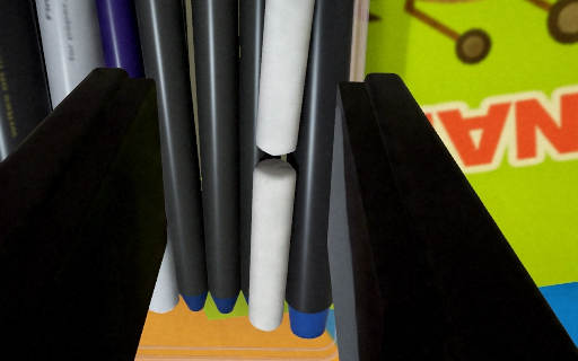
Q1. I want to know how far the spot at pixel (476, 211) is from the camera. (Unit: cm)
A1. About 4.8 cm.

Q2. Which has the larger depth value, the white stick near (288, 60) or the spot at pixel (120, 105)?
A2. The white stick near (288, 60), it's more distant.

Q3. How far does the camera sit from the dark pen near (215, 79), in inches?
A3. About 5.2 in from the camera.

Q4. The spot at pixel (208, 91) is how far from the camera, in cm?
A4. Somewhere near 13.4 cm.

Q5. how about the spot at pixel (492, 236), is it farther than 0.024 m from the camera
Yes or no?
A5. yes

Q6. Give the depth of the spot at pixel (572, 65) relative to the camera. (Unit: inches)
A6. Approximately 6.0 in.

